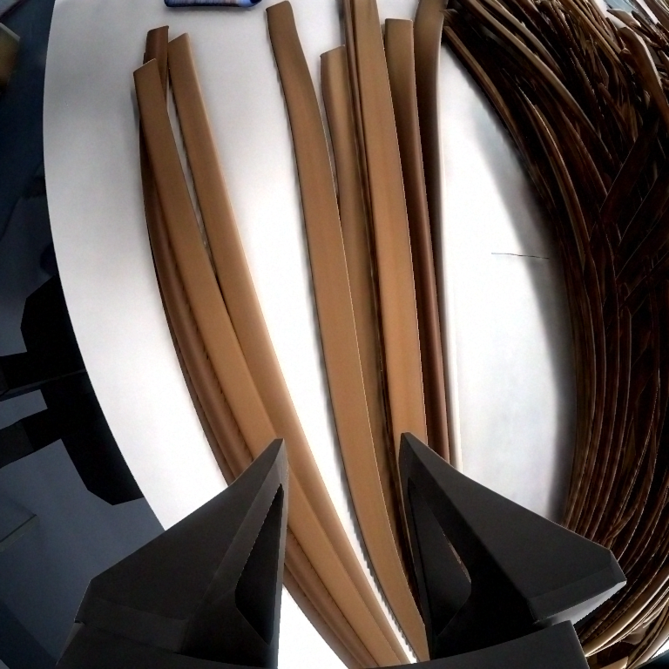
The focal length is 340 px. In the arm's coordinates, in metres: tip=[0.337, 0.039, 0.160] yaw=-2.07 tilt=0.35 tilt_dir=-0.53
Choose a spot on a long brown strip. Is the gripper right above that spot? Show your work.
Long brown strip: at (206, 379)
Where the gripper would land: (337, 399)
Error right in the image ≈ -0.067 m
Error up in the image ≈ 0.012 m
Image right, in the arm's axes = (cos(yaw), sin(yaw)) = (cos(-2.07), sin(-2.07)) = (-0.479, -0.878)
Image up, in the arm's axes = (-sin(yaw), cos(yaw)) = (0.878, -0.479)
Move = error right · image right + error up · image up = -0.067 · (-0.479, -0.878) + 0.012 · (0.878, -0.479) = (0.043, 0.053) m
Target = tip + move = (0.337, 0.039) + (0.043, 0.053) = (0.380, 0.092) m
Distance to move = √(0.043² + 0.053²) = 0.068 m
Lined up (within 0.02 m)? 0.068 ≥ 0.02, so no
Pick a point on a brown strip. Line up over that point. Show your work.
Brown strip: at (228, 267)
Where the gripper would land: (337, 399)
Error right in the image ≈ -0.053 m
Error up in the image ≈ 0.069 m
Image right, in the arm's axes = (cos(yaw), sin(yaw)) = (cos(-2.07), sin(-2.07)) = (-0.479, -0.878)
Image up, in the arm's axes = (-sin(yaw), cos(yaw)) = (0.878, -0.479)
Move = error right · image right + error up · image up = -0.053 · (-0.479, -0.878) + 0.069 · (0.878, -0.479) = (0.086, 0.013) m
Target = tip + move = (0.337, 0.039) + (0.086, 0.013) = (0.423, 0.052) m
Distance to move = √(0.086² + 0.013²) = 0.087 m
Lined up already (within 0.02 m)? 0.087 ≥ 0.02, so no
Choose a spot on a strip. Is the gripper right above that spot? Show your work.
Strip: at (348, 16)
Where the gripper would land: (337, 399)
Error right in the image ≈ 0.017 m
Error up in the image ≈ 0.236 m
Image right, in the arm's axes = (cos(yaw), sin(yaw)) = (cos(-2.07), sin(-2.07)) = (-0.479, -0.878)
Image up, in the arm's axes = (-sin(yaw), cos(yaw)) = (0.878, -0.479)
Move = error right · image right + error up · image up = 0.017 · (-0.479, -0.878) + 0.236 · (0.878, -0.479) = (0.199, -0.128) m
Target = tip + move = (0.337, 0.039) + (0.199, -0.128) = (0.536, -0.089) m
Distance to move = √(0.199² + (-0.128)²) = 0.237 m
Lined up (within 0.02 m)? 0.237 ≥ 0.02, so no
